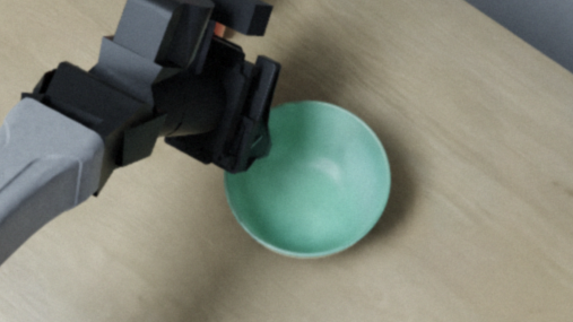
<question>What depth would a depth sensor at the camera report for the green bowl located at (303, 174), in centimeters?</question>
<answer>It's roughly 99.2 centimetres from the lens.</answer>
<question>How much distance separates the camera from the surface at (168, 206), in centimeters?</question>
<answer>The depth is 98.6 centimetres.</answer>
<question>What distance separates the surface at (391, 211) from the camera, in centimeters?</question>
<answer>98.4 centimetres from the camera.</answer>
